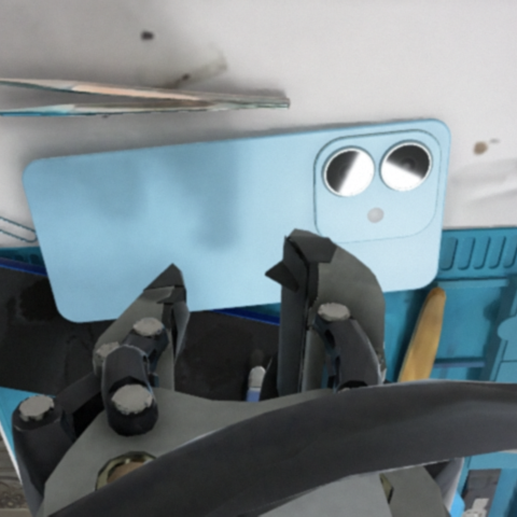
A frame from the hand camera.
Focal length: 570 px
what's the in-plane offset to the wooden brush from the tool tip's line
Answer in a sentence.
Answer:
Jog 3.5 inches to the right and 2.4 inches down.
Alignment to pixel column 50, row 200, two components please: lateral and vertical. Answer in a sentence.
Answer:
The move is 2.7 inches to the left and 0.7 inches up.
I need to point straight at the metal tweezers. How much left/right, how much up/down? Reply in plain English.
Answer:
Needs 2.1 inches to the left and 2.1 inches up to point at the metal tweezers.
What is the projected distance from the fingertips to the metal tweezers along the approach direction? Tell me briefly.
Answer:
Around 1.4 inches to go.
